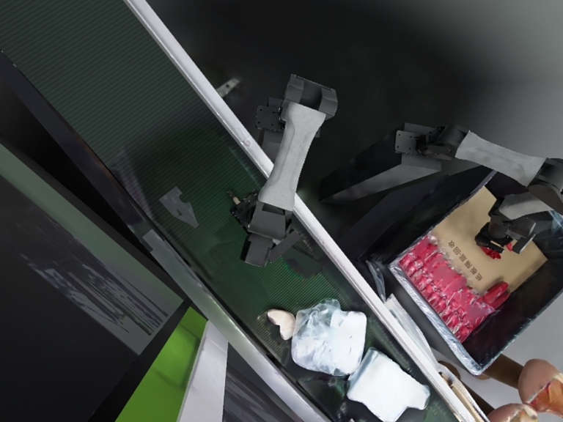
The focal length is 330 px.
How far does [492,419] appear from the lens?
59.14 inches

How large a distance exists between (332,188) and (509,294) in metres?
0.92

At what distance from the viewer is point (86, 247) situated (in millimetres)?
875

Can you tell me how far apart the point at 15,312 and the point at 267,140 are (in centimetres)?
72.7

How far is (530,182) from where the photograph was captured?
0.85 metres

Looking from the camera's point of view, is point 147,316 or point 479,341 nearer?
point 147,316

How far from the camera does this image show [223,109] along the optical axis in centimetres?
87.6

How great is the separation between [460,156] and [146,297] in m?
0.97

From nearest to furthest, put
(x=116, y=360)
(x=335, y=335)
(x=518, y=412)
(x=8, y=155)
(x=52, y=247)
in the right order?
(x=116, y=360), (x=52, y=247), (x=335, y=335), (x=8, y=155), (x=518, y=412)

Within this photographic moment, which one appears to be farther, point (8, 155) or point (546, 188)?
point (8, 155)

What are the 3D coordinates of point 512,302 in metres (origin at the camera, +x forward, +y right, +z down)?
(1.269, 0.898, 0.354)

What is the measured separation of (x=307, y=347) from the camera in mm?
912

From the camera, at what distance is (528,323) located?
1.15 metres

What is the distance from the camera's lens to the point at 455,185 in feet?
4.45

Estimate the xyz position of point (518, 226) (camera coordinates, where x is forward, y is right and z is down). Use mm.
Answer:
(1070, 777, 52)

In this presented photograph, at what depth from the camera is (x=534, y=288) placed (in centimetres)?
126.3

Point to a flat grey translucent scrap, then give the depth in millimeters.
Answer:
[172,206], 858 millimeters

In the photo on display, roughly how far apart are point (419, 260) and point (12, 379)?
1229mm
